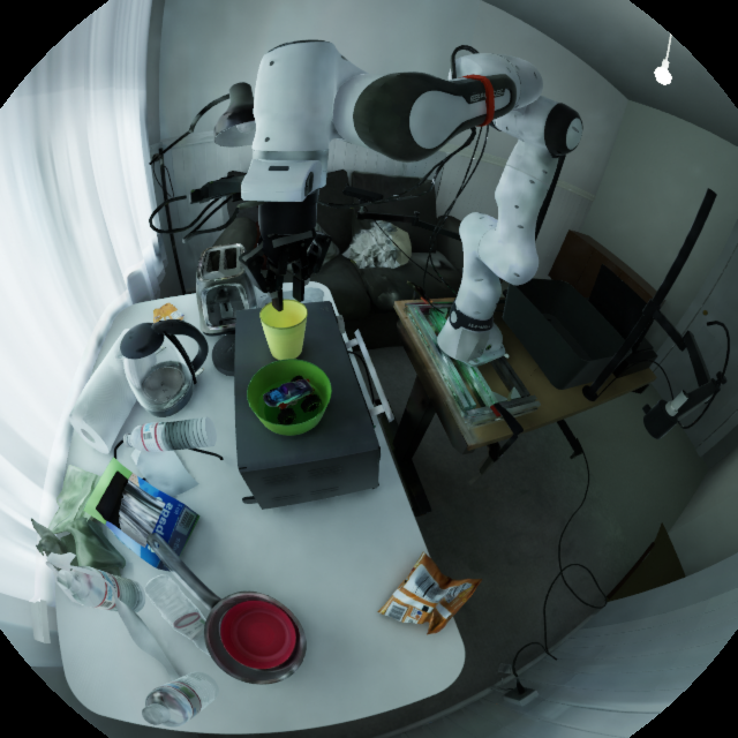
the depth at the zip bag box seen at x=129, y=521 in inches?
15.7 inches

the depth at the red bowl seen at x=242, y=631 in inches?
13.9 inches

the depth at the bottle seen at x=166, y=442 in inches?
20.8 inches

the depth at the glass kettle seen at x=153, y=386 in inches?
21.6 inches

the depth at the orange snack bag seen at x=445, y=594 in inches?
15.8 inches

the depth at point x=212, y=669 in inches?
11.6 inches

How far off is point x=481, y=398 from whoever took this picture in inches?
32.2 inches

Quick one: depth of point x=516, y=336 in inches?
42.4 inches

